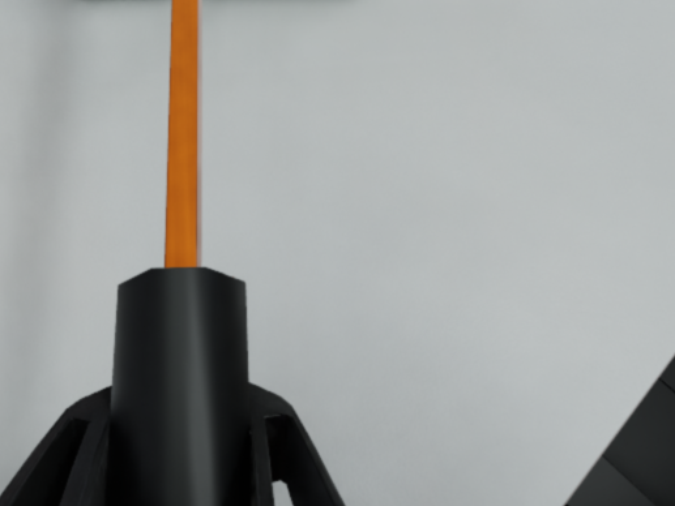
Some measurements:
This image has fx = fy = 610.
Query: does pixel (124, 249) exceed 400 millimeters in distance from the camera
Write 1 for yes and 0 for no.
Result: 0
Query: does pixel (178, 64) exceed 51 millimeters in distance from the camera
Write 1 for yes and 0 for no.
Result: 1
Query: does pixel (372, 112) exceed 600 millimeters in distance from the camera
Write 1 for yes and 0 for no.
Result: 0
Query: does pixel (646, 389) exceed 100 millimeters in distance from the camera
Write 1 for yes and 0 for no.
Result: 1
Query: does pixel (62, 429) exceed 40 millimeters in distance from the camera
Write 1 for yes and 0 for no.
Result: 1
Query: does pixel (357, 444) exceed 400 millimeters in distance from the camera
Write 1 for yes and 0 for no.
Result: 0
